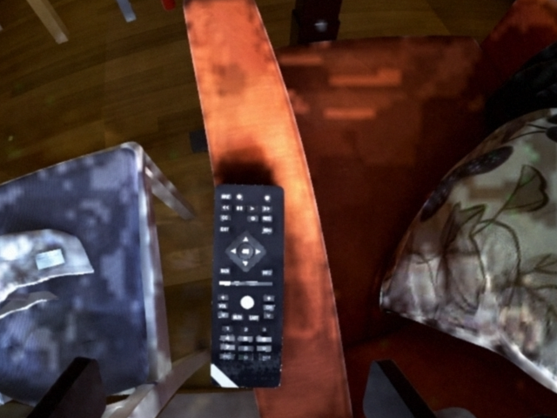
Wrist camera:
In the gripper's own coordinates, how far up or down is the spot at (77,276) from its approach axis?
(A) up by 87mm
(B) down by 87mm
(B) down by 87mm
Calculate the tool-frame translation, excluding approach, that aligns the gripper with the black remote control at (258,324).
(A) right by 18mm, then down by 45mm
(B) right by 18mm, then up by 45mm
(A) right by 18mm, then down by 45mm
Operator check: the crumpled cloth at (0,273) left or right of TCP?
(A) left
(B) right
(A) left
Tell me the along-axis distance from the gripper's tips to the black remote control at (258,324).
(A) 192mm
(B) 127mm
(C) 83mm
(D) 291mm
(B) 127mm
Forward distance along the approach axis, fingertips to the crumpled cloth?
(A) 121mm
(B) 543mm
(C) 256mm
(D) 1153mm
(C) 256mm
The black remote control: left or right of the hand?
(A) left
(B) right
(B) right
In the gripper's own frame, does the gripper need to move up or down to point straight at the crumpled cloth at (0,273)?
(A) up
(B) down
(B) down
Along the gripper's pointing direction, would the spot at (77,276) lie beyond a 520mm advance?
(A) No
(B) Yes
(A) No
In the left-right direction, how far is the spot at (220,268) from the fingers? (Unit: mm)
left by 11mm
